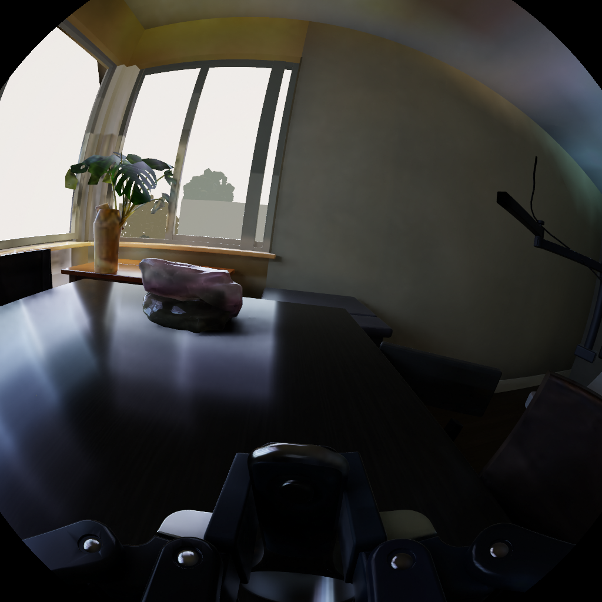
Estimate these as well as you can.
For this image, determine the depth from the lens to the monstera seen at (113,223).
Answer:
738 millimetres
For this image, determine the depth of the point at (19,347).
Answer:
215 millimetres
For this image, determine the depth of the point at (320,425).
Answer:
244 millimetres
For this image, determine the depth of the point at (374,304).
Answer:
1371 millimetres
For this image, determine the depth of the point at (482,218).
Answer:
1291 millimetres
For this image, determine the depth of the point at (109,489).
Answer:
112 millimetres
